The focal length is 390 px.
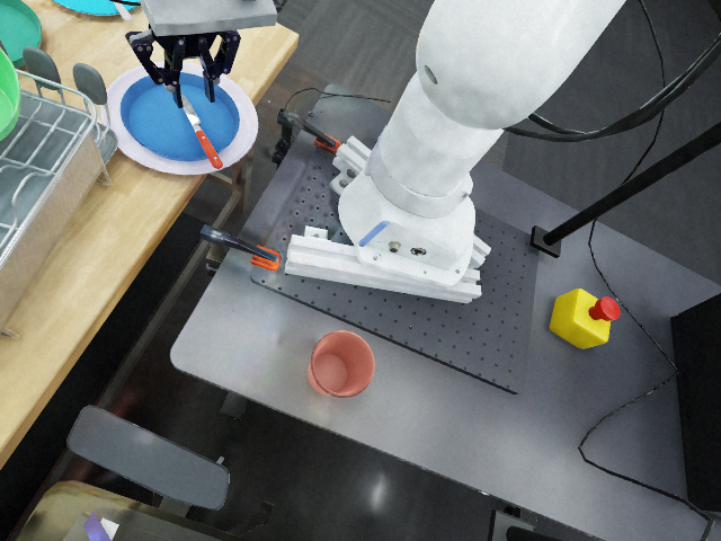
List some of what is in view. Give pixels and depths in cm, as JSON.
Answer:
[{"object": "grey dish rack", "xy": [52, 175], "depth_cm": 55.5}, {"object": "stop button", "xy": [569, 311], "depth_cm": 65.8}, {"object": "butter knife", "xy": [213, 157], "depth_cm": 63.0}, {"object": "salmon-pink cup", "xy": [332, 374], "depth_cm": 54.3}]

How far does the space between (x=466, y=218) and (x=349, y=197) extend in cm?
16.6

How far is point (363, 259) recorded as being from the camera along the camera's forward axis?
1.803ft

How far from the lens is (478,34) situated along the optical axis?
0.228m

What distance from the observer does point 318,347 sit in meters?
0.475

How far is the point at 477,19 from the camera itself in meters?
0.225

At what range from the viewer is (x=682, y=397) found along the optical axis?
2.340ft

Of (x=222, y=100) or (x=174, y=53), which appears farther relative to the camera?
(x=222, y=100)

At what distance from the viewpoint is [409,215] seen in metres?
0.492

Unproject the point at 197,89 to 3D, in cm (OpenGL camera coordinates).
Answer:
(-29.8, 33.1, -71.4)

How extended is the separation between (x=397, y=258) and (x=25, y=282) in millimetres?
461

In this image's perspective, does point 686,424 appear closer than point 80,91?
No

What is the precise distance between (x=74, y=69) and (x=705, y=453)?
1.098 metres

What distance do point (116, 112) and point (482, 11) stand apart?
0.649 m

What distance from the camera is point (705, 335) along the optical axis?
0.699 meters

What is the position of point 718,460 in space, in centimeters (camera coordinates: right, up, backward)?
(55.8, -29.6, -60.9)

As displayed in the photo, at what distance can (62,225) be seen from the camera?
1.637 feet

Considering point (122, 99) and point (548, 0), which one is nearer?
point (548, 0)
